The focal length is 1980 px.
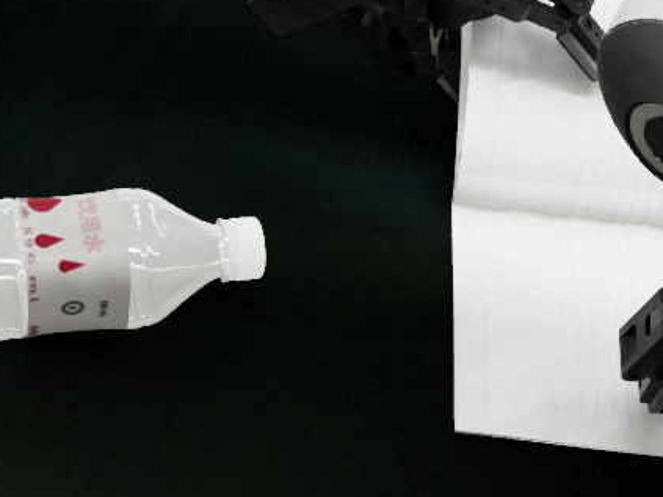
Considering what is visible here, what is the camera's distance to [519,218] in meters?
1.07

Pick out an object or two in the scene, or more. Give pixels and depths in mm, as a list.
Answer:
- clear plastic bottle (162, 259): 952 mm

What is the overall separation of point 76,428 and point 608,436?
0.857 feet

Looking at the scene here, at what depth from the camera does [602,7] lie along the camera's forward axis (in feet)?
3.50

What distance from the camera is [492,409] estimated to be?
0.98 m

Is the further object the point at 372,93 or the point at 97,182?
the point at 372,93

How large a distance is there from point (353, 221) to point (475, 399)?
12.9 centimetres

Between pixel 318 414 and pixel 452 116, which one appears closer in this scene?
pixel 318 414

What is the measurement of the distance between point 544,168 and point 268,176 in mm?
149

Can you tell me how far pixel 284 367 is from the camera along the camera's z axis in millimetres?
986

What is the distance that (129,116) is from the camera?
3.570ft

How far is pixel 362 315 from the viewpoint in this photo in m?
1.01

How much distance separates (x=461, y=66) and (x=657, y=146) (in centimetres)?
32.5

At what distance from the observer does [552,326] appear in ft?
3.35

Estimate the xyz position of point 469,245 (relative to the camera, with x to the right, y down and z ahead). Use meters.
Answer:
(0.073, -0.002, 1.051)

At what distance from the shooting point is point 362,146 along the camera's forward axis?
109.4 cm

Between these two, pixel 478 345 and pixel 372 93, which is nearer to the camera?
pixel 478 345

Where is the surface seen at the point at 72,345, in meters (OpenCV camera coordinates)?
(-0.128, 0.048, 0.979)
